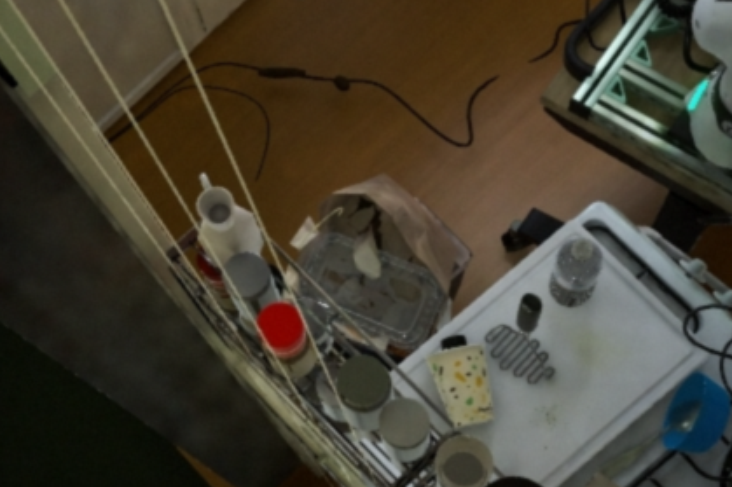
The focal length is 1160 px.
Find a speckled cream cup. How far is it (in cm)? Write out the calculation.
Position in the image: (474, 402)
Edges: (454, 347), (471, 425)
Span in pixels = sqrt((471 - 454)**2 + (425 - 347)**2) = 80 px
True span ~ 11.5 cm
Depth = focal length * true span / span in pixels = 1160 * 11.5 / 80 = 166.8 cm
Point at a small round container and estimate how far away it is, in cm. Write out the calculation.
Position in the image: (455, 461)
Edges: (435, 471), (492, 471)
Span in pixels = 492 - 435 = 57 px
True span ~ 4.5 cm
Depth = focal length * true span / span in pixels = 1160 * 4.5 / 57 = 91.6 cm
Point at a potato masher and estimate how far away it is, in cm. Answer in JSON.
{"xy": [528, 325], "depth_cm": 152.2}
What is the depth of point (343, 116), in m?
2.942
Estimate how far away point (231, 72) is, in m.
3.030
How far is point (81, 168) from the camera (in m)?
0.906
